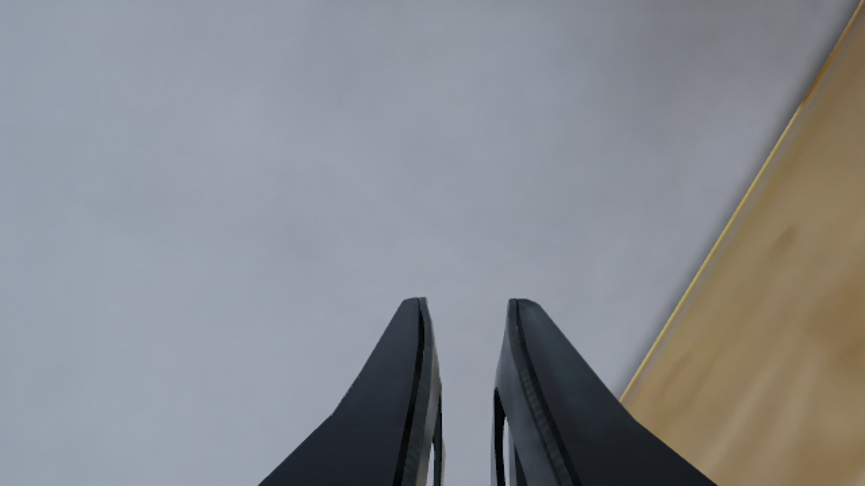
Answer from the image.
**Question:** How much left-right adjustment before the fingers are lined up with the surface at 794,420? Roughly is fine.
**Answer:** 21 cm right

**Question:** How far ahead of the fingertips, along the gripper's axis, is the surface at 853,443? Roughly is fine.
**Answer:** approximately 20 cm

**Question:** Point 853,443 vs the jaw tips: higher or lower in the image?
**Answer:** lower

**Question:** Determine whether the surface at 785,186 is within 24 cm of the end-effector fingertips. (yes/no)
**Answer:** no

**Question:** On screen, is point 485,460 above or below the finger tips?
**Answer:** below

